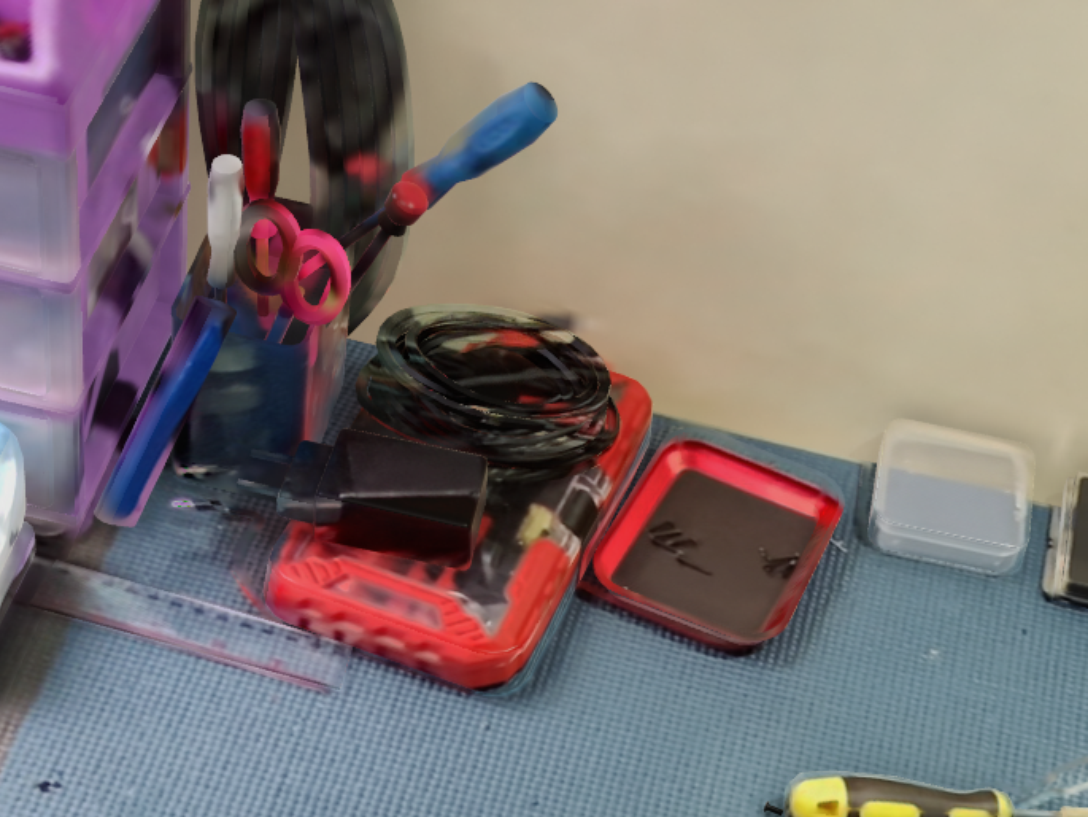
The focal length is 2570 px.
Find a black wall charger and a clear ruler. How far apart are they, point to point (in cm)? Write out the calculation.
Black wall charger: pixel (396, 512), depth ≈ 102.0 cm
Clear ruler: pixel (188, 627), depth ≈ 103.3 cm
Difference in the image plane ≈ 9.6 cm
Depth difference = 103.3 - 102.0 = 1.3 cm
Distance = √(difference in the image plane² + depth difference²) = √(9.6² + 1.3²) = 9.7 cm
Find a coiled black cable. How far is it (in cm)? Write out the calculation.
Location: (547, 375)
Edge pixels: (376, 335), (617, 442)
Apparent size = √((617 - 376)² + (442 - 335)²) = 264 px
Real size ≈ 11.1 cm
Distance from the camera = focal length · real size / apparent size = 2570 · 11.1 / 264 = 108.1 cm
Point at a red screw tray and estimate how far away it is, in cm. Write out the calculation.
Location: (756, 549)
Edge pixels: (626, 499), (814, 571)
Apparent size = √((814 - 626)² + (571 - 499)²) = 201 px
Real size ≈ 8.5 cm
Distance from the camera = focal length · real size / apparent size = 2570 · 8.5 / 201 = 108.7 cm
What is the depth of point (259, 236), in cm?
105.2
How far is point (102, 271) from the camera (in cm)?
104.8
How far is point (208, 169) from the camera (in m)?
1.10
